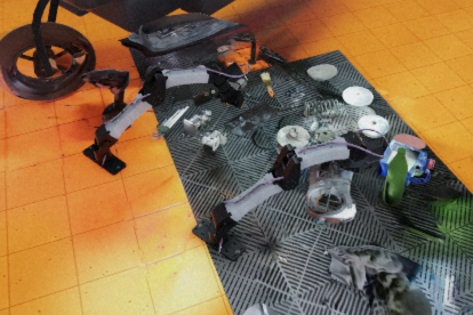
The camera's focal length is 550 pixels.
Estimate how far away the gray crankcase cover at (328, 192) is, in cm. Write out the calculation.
Physical size: about 16.1 cm
Edge pixels: (307, 192), (350, 192)
Size in the image = 350 - 307 = 43 px
Depth = focal length * physical size / size in the image = 550 * 16.1 / 43 = 205.9 cm
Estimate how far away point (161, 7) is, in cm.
249.1
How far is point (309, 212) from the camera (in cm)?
200.5
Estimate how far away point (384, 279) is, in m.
1.748
